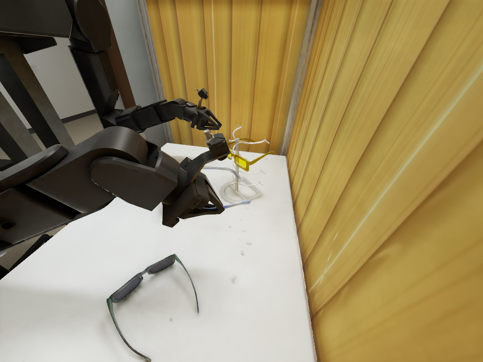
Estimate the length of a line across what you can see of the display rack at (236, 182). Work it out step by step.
Real size: about 16.1 cm
Edge pixels: (222, 185), (259, 196)
Size in pixels = sqrt((259 - 222)^2 + (196 - 185)^2) = 39 px
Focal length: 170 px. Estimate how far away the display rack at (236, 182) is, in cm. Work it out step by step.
Distance from the camera = focal length * real size / size in pixels = 170 * 16.1 / 39 = 70.2 cm
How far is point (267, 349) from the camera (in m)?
0.321
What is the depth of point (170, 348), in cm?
31.5
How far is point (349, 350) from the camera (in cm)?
24.2
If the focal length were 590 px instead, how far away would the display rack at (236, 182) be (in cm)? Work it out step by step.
Distance from the camera = focal length * real size / size in pixels = 590 * 16.1 / 39 = 243.6 cm
